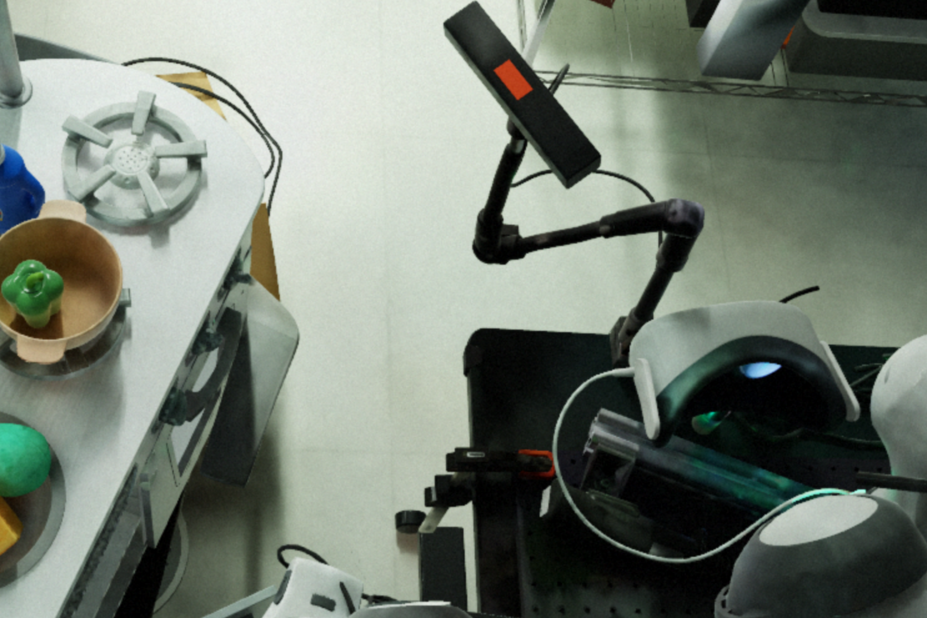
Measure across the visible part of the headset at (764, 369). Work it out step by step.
Actual size ≈ 20.7 cm
Opposite edges: (634, 380), (838, 363)
Size in pixels = sqrt((838 - 634)^2 + (380 - 363)^2) = 205 px
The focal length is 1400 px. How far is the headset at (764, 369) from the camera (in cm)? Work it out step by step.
Distance from the camera = focal length * actual size / size in pixels = 1400 * 20.7 / 205 = 141.4 cm
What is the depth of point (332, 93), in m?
2.518
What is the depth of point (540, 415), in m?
1.448
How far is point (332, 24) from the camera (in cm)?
258.8
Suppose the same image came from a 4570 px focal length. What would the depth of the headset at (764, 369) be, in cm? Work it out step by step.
Distance from the camera = focal length * actual size / size in pixels = 4570 * 20.7 / 205 = 461.5 cm
